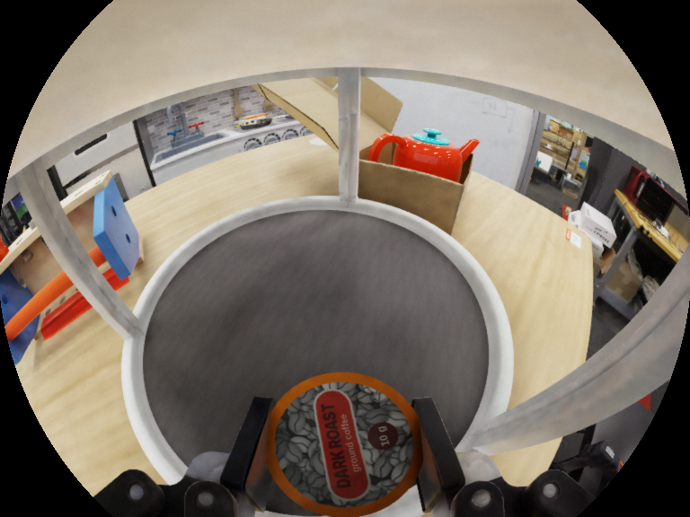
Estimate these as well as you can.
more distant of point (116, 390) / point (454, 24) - point (116, 390)
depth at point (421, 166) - 28.5 centimetres
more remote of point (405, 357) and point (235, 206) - point (235, 206)
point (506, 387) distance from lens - 10.5 centimetres
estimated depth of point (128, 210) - 34.9 centimetres
